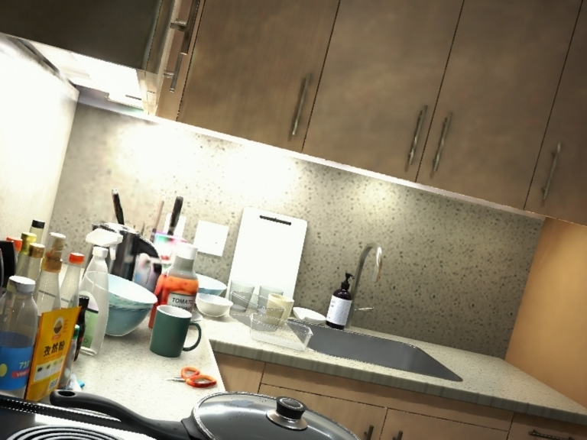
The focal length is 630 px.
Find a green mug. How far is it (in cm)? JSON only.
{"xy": [179, 319], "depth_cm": 152.0}
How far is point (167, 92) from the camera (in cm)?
200.1
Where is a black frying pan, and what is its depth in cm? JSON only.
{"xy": [145, 425], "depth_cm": 81.4}
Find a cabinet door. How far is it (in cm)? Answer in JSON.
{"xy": [270, 53], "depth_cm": 203.0}
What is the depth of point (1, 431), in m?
0.866
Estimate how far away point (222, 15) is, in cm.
199.8
